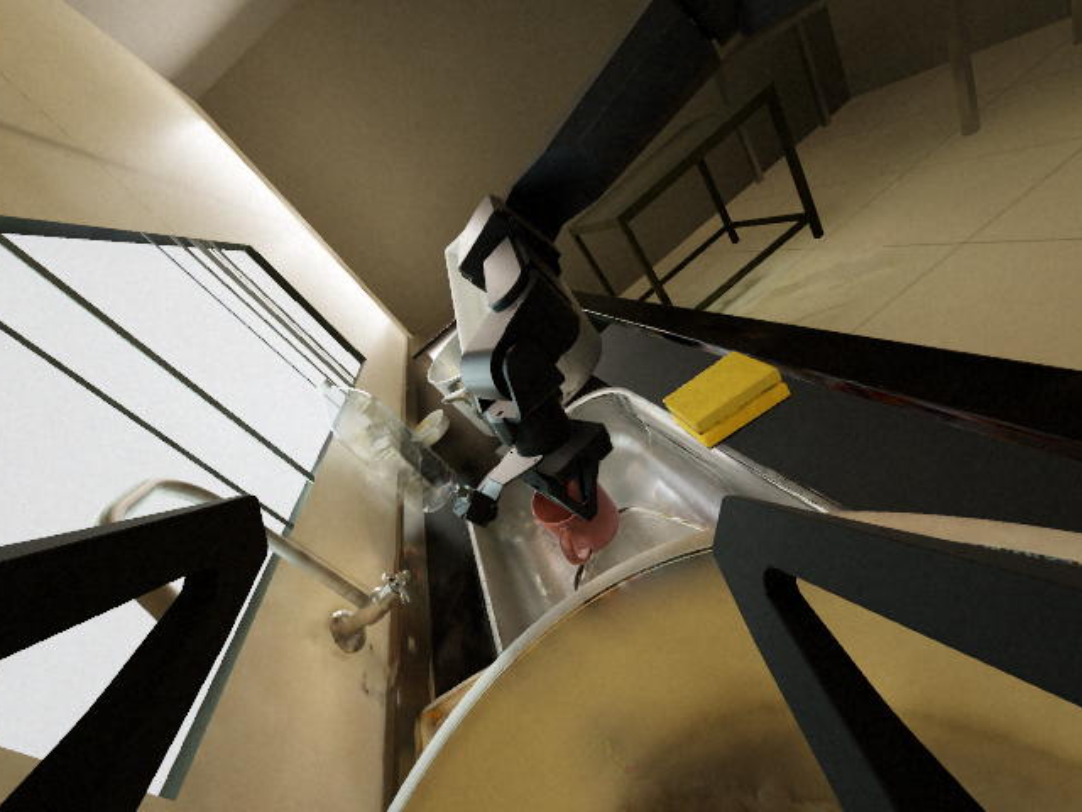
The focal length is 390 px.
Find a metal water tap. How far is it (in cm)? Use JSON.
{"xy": [340, 625], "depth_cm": 44.3}
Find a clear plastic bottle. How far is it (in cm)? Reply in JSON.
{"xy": [420, 486], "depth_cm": 73.8}
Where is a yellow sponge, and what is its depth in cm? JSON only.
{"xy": [695, 408], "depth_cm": 46.9}
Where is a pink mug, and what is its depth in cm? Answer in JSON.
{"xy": [563, 523], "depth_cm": 39.0}
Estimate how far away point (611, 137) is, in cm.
39.5
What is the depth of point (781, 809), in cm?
22.4
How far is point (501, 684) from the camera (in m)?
0.21
